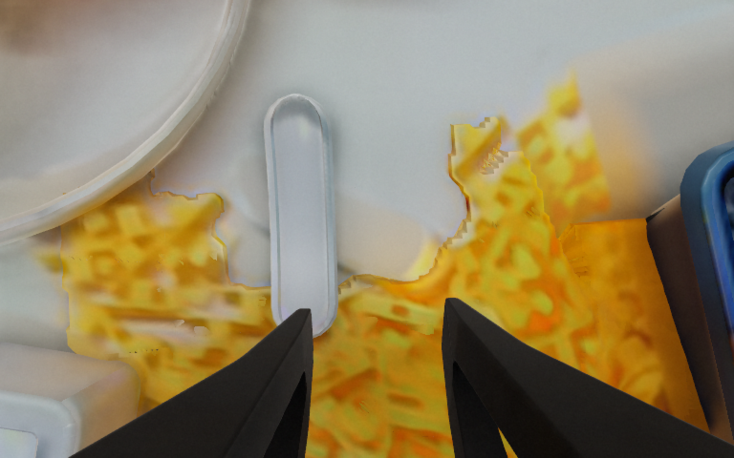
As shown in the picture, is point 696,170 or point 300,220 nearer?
point 696,170

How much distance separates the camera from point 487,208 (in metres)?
0.163

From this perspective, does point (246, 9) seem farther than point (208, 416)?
Yes

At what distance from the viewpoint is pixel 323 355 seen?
0.532 ft

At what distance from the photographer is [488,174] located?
16.3cm

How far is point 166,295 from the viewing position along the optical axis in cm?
16.2

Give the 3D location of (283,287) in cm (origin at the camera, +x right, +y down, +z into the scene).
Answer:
(-2.5, 1.8, 16.1)

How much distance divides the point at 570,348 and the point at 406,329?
0.160 feet

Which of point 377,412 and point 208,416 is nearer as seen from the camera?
point 208,416

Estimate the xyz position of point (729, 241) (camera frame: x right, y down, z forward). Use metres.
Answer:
(0.077, 0.003, 0.113)

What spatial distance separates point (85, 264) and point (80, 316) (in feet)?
0.052

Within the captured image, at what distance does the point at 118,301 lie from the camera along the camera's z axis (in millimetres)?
161

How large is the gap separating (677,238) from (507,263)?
0.046 m

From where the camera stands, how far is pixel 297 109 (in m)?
0.157

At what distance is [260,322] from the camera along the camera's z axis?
162 mm

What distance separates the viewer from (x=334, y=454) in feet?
0.522

